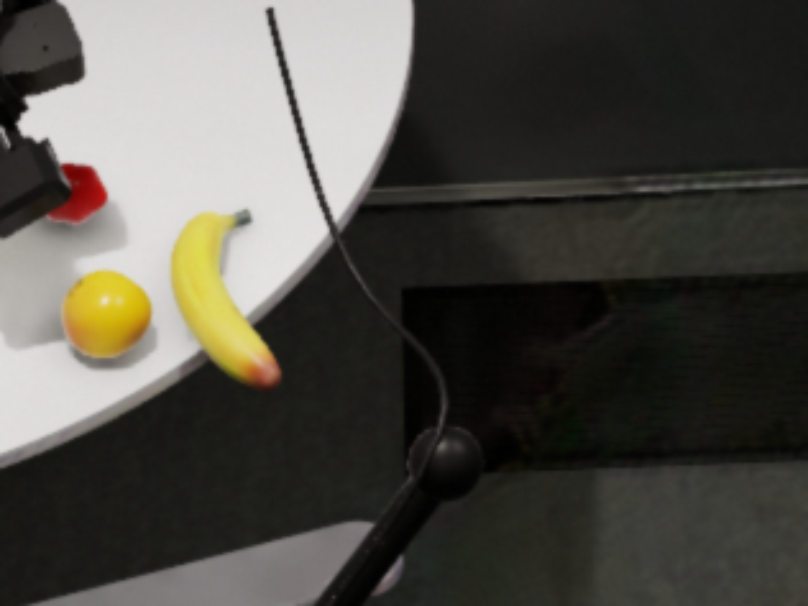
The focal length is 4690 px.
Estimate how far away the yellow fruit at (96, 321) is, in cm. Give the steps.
Physical size ≈ 5.9 cm
Endpoints: (73, 345), (135, 282)
Size in the image = √((135 - 73)² + (345 - 282)²) = 88 px
Distance from the camera = focal length × physical size / size in the image = 4690 × 5.9 / 88 = 314.4 cm
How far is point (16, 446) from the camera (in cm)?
311.3
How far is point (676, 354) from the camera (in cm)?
421.2
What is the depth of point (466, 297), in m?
4.282
